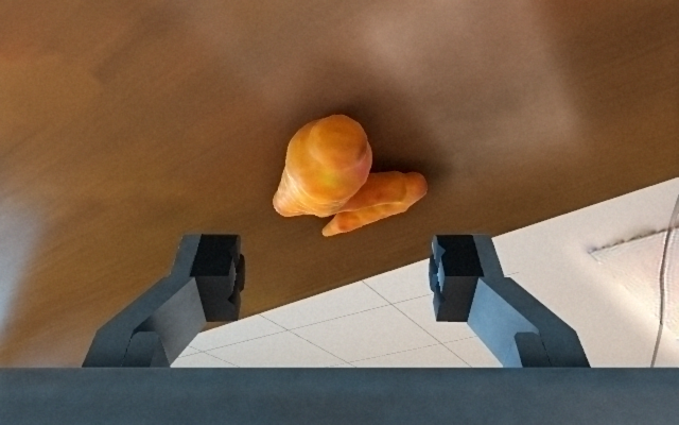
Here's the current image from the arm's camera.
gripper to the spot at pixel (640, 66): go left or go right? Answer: Right.
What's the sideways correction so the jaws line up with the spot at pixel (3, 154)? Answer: Left by 0.119 m.
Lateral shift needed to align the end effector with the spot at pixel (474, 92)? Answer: Right by 0.043 m.
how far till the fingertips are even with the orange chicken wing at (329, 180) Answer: About 0.022 m.
